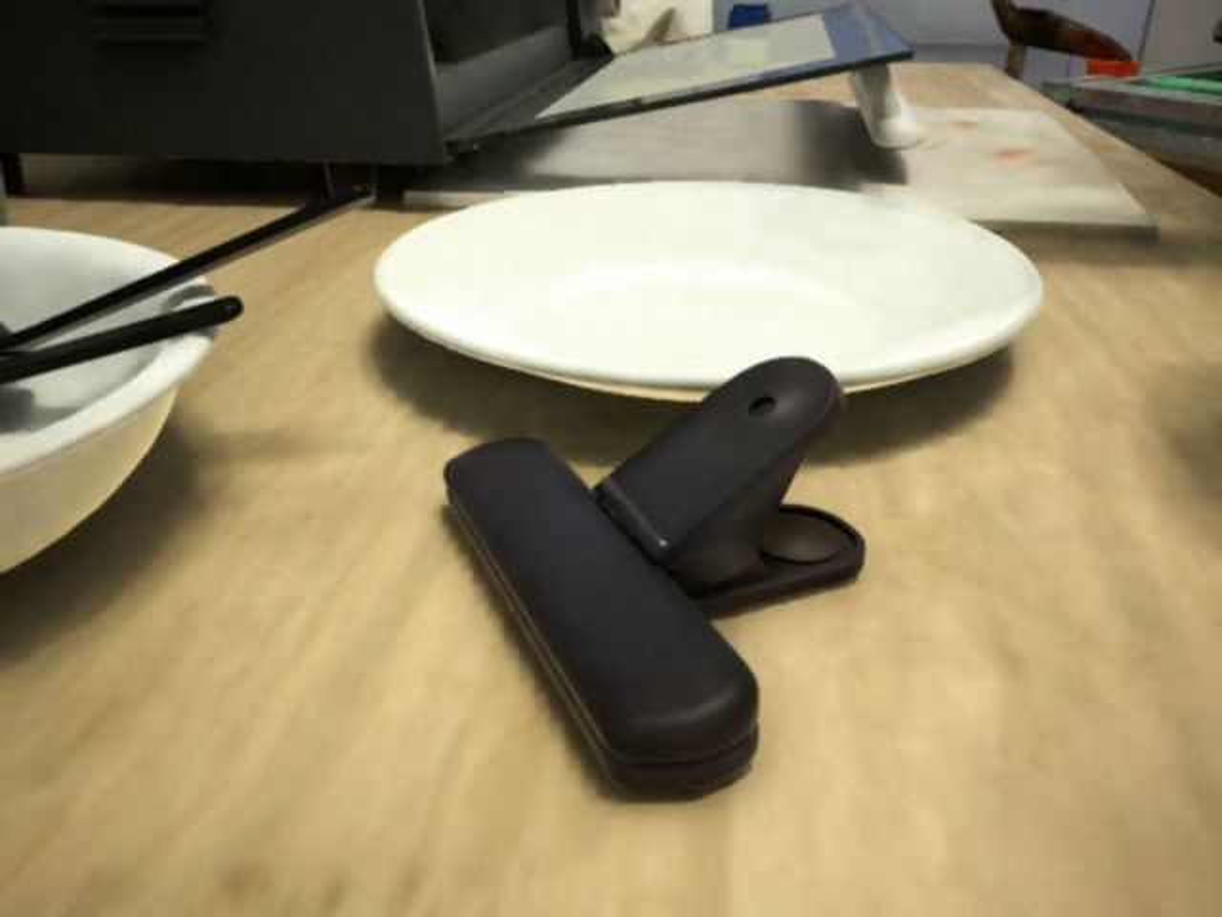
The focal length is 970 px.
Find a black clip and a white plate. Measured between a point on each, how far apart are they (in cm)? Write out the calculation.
Black clip: at (617, 616), depth ~ 13.7 cm
White plate: at (531, 283), depth ~ 29.2 cm
Difference in the image plane ~ 7.9 cm
Depth difference = 29.2 - 13.7 = 15.5 cm
Distance = sqrt(difference in the image plane**2 + depth difference**2) = sqrt(7.9**2 + 15.5**2) = 17.4 cm
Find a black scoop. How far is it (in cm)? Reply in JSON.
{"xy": [16, 373], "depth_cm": 17.1}
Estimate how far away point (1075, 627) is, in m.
0.154
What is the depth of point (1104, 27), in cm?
162.7
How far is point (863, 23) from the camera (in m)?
0.455
